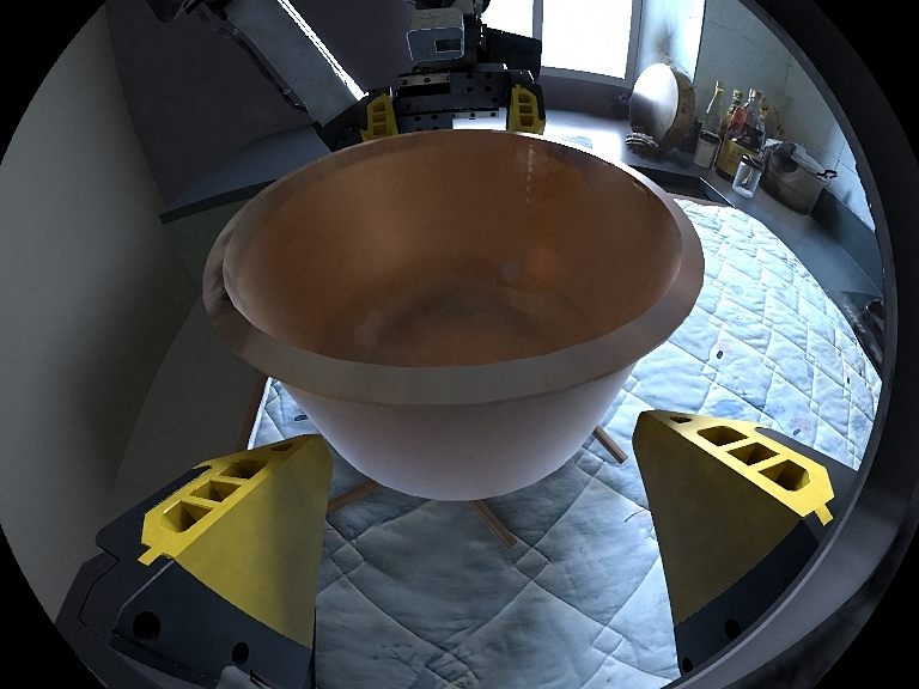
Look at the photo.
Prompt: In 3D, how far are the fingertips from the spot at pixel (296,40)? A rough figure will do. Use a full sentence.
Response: From the end effector fingertips to the spot at pixel (296,40) it is 0.40 meters.

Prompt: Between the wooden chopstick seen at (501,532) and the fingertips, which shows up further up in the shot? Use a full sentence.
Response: The fingertips are further up in the shot.

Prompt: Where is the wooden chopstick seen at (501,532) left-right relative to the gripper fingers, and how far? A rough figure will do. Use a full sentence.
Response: Laterally, the wooden chopstick seen at (501,532) lies away from the gripper tips by 0.02 meters right.

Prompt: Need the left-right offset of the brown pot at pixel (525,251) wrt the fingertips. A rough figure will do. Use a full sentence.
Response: The lateral shift required before the jaws line up with the brown pot is 0.05 meters right.

